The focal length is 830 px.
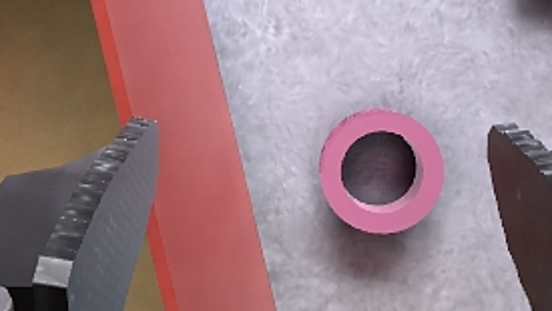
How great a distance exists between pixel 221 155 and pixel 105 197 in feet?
0.531

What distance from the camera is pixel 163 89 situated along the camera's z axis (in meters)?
0.204

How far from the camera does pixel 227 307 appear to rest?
22.1 centimetres

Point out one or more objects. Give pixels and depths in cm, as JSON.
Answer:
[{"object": "pink spool", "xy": [338, 137], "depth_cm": 28.3}]

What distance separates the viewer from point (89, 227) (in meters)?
0.087

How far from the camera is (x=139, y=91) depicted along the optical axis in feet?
0.599

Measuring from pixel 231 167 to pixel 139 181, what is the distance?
0.151 m

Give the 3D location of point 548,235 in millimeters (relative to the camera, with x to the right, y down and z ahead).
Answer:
(33, 10, 100)

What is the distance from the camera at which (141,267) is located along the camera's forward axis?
29.1cm

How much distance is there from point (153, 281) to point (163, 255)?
11.8 cm

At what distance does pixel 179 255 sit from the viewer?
186 mm

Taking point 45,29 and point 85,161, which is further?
point 45,29

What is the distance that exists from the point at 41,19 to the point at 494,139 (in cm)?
20.1

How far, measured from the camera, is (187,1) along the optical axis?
0.256 meters

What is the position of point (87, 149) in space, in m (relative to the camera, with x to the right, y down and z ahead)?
(-0.065, -0.002, 0.288)

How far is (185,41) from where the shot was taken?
240mm
